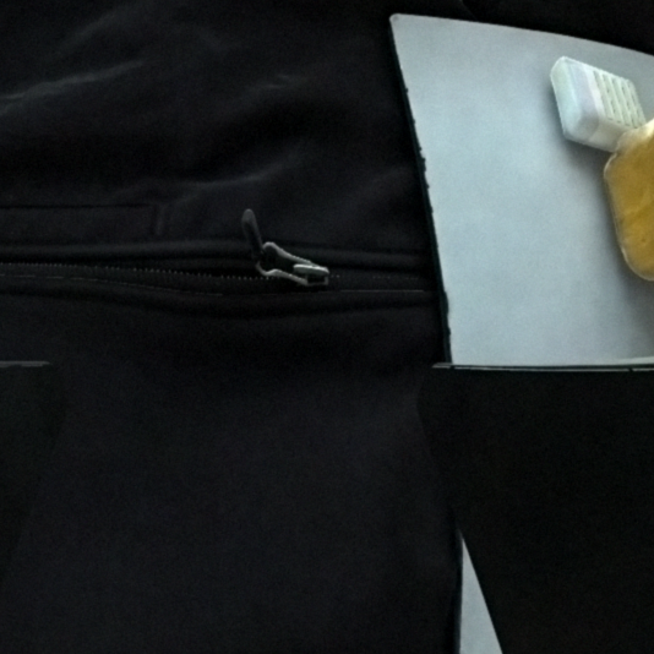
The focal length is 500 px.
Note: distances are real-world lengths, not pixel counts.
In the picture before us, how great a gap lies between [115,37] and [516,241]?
19.2cm

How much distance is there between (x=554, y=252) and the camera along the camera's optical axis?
0.195m

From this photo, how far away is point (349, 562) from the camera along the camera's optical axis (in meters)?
0.156

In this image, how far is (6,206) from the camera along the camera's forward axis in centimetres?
16.2

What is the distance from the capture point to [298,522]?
160 mm

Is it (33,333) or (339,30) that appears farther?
(339,30)

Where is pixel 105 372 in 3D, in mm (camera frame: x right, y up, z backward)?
(-74, -18, -157)

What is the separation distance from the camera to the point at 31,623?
11.8 cm

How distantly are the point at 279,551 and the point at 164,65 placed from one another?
189mm

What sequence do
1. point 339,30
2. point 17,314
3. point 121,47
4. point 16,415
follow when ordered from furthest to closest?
1. point 339,30
2. point 121,47
3. point 17,314
4. point 16,415

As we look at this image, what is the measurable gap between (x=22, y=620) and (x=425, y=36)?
0.290 metres

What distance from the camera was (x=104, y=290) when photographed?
15.3cm

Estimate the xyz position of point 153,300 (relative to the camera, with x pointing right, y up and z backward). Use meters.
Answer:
(-0.057, 0.008, -0.155)

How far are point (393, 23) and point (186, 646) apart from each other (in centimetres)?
27.0

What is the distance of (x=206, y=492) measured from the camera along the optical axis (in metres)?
0.159

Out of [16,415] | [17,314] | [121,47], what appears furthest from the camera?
[121,47]

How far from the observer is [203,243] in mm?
162

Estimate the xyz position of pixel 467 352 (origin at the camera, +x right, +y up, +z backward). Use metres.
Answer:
(0.052, -0.010, -0.180)

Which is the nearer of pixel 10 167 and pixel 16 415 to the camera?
pixel 16 415

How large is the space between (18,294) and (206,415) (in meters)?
0.080

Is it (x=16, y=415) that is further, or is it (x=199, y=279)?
(x=199, y=279)

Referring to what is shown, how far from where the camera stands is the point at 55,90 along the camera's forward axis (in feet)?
0.537
